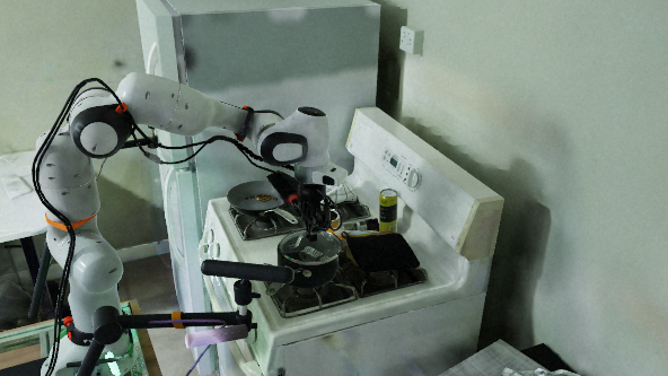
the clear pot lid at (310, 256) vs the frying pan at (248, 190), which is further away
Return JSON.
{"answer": "frying pan"}
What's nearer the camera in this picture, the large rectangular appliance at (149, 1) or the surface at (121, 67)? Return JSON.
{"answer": "large rectangular appliance at (149, 1)"}
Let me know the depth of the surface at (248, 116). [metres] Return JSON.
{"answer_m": 1.41}
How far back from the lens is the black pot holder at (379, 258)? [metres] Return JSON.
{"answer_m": 1.64}
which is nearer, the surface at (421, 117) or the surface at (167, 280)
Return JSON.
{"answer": "surface at (421, 117)"}
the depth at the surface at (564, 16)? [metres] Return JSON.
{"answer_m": 1.41}
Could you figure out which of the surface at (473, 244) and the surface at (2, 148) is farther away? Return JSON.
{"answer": "surface at (2, 148)"}
